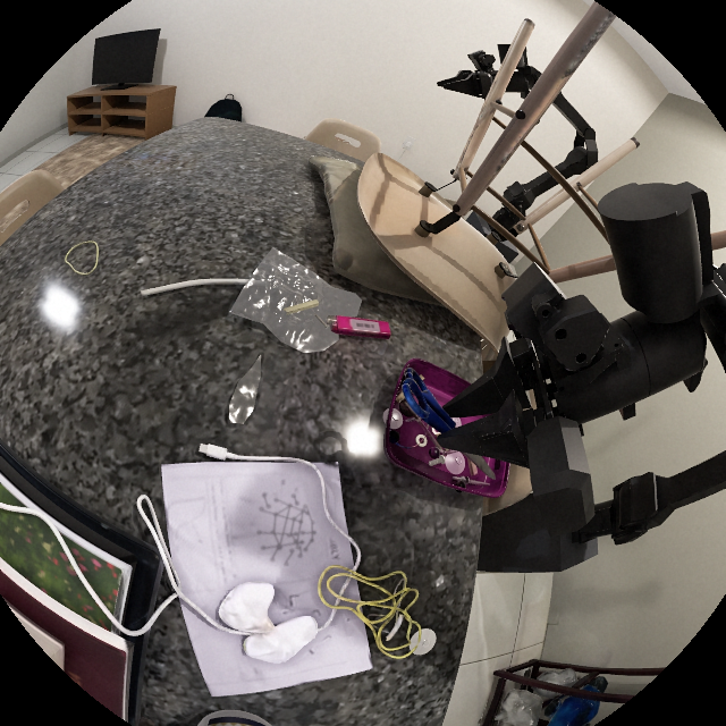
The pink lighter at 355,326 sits 14 inches from the camera.
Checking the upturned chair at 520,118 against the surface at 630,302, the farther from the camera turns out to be the upturned chair at 520,118.
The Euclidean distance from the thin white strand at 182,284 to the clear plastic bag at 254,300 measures 4 inches.
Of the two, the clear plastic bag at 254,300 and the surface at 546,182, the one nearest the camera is the clear plastic bag at 254,300.
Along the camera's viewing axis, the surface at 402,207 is 17 inches out.
